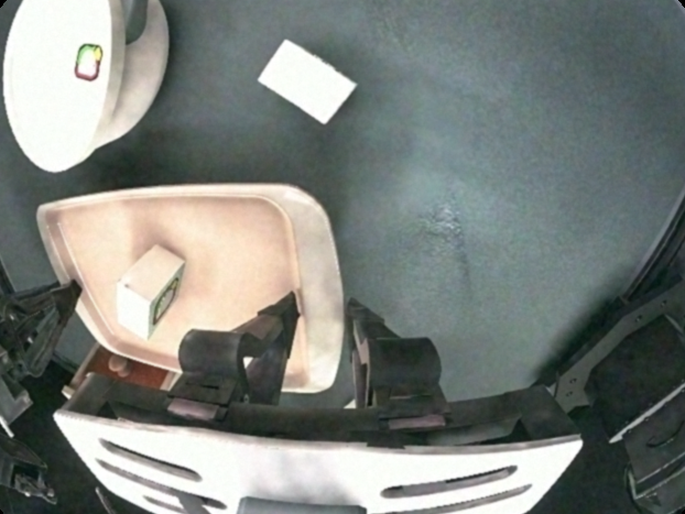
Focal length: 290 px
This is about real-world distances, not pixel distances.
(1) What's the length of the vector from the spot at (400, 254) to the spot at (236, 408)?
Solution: about 0.147 metres
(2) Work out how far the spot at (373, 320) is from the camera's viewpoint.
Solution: about 0.119 metres
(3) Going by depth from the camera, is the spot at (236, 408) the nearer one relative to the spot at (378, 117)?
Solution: yes
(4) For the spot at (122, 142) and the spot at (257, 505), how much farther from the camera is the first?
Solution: about 0.108 metres
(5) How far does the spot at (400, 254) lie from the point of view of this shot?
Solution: about 0.190 metres
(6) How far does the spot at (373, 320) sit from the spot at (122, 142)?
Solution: about 0.200 metres
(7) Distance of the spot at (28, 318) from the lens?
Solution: about 0.131 metres
